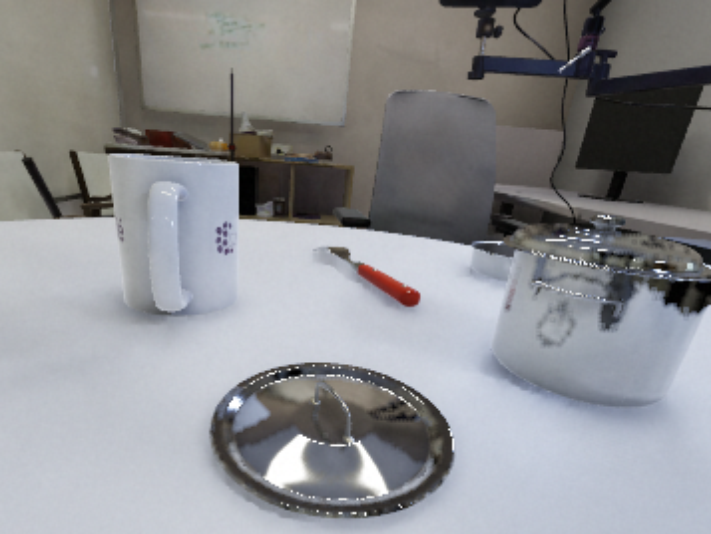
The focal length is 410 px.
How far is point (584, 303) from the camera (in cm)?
18.9
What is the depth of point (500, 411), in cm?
19.3
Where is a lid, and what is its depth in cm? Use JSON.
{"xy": [640, 254], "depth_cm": 17.9}
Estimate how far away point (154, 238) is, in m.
0.212
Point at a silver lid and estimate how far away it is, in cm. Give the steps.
Location: (301, 463)
Edge pixels: (209, 440), (454, 440)
Size in the image = 454 - 209 = 245 px
True size: about 9.7 cm
Depth = focal length * true size / size in the image = 410 * 9.7 / 245 = 16.2 cm
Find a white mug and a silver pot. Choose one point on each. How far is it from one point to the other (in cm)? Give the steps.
White mug: at (156, 232), depth: about 21.2 cm
Silver pot: at (542, 311), depth: about 20.4 cm
Difference in the image plane: about 20.2 cm
Depth difference = 21.2 - 20.4 = 0.8 cm
Total distance = sqrt(difference in the image plane^2 + depth difference^2) = sqrt(20.2^2 + 0.8^2) = 20.2 cm
